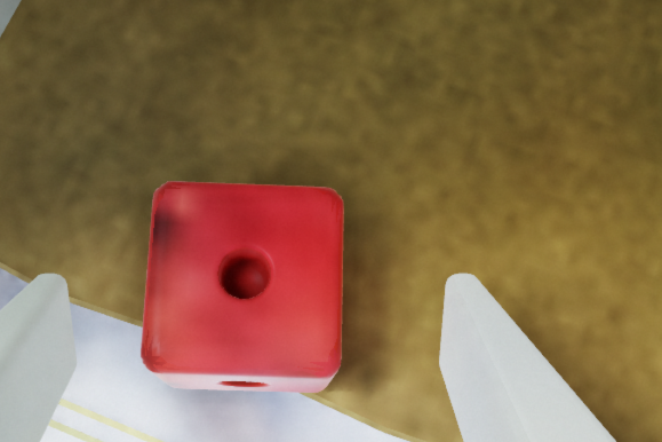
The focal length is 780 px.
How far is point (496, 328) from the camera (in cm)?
11.3
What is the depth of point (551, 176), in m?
0.181
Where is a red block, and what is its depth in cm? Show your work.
Pixel: (250, 252)
Edge pixels: (146, 283), (342, 291)
Span in the image = sqrt((342 - 146)**2 + (291 - 283)**2) = 196 px
Physical span ~ 3.4 cm
Depth = focal length * physical span / span in the image = 780 * 3.4 / 196 = 13.5 cm
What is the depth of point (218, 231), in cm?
13.9
